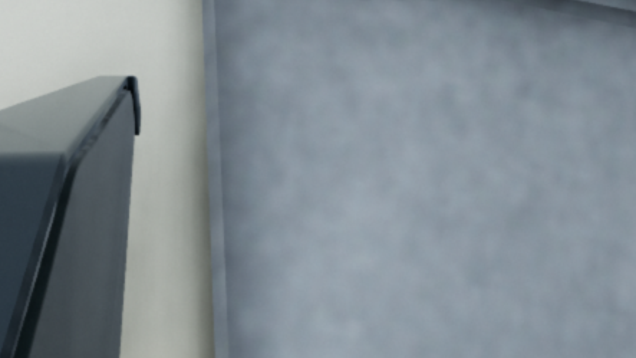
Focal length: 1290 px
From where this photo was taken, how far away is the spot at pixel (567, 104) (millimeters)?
approximately 142 millimeters

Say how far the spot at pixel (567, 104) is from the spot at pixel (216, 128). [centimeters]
approximately 3.9 centimeters

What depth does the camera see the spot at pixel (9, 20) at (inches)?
approximately 5.6 inches

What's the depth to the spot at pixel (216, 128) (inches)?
approximately 5.4 inches

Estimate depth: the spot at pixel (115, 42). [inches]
approximately 5.6 inches

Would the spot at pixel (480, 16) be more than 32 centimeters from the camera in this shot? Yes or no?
no

